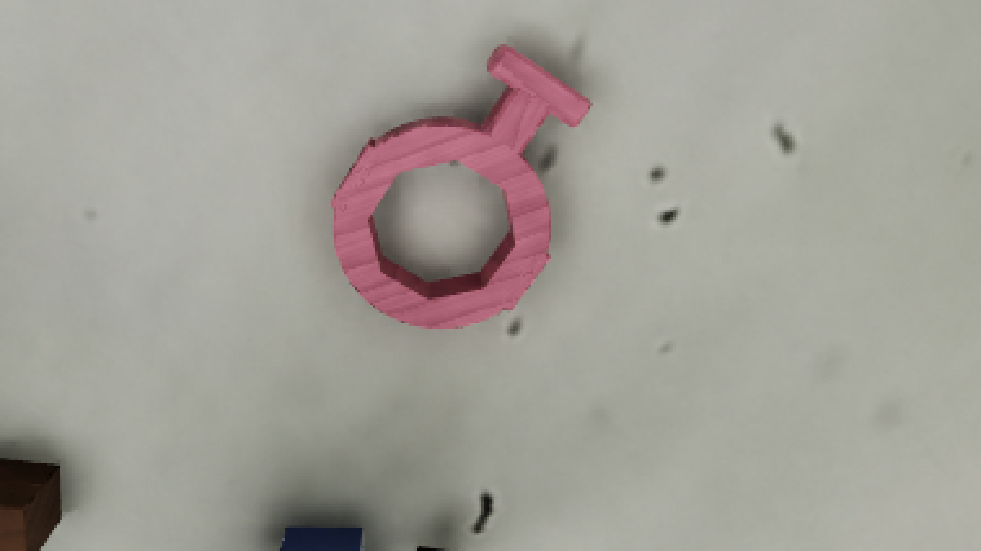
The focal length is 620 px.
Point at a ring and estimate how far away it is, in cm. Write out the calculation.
Location: (430, 138)
Edge pixels: (383, 312), (545, 70)
Size in pixels = √((545 - 383)² + (312 - 70)²) = 291 px
Physical size ≈ 4.8 cm
Depth = focal length × physical size / size in pixels = 620 × 4.8 / 291 = 10.2 cm
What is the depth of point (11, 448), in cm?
12.3
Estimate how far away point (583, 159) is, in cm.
10.6
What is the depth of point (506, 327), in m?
0.12
